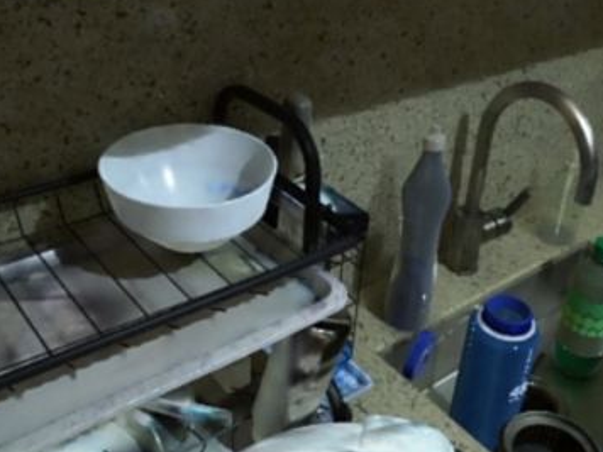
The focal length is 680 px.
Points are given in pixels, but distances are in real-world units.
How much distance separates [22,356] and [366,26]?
54.2 cm

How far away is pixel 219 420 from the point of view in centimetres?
67.8

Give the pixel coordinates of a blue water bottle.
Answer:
[508,363]

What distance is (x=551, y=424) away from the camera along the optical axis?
64.9cm

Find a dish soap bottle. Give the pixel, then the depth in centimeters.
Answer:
[422, 237], 91.7 centimeters

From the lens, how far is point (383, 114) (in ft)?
3.063

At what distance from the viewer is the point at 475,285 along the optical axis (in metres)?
1.107

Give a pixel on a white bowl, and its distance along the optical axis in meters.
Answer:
[190, 170], 0.706 meters

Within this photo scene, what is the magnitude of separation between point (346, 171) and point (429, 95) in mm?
171

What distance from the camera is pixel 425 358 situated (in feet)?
3.111

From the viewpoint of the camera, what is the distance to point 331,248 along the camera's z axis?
0.581 meters

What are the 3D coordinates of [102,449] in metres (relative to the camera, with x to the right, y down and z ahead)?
(-0.206, 0.233, 0.739)

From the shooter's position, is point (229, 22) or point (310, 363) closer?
point (310, 363)

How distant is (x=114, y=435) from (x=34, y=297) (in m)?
0.194

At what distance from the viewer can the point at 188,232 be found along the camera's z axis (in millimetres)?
582

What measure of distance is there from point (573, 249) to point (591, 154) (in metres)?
0.403

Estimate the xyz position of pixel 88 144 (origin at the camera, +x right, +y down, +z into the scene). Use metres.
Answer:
(-0.212, -0.083, 0.697)

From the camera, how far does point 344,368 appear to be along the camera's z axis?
85.0cm
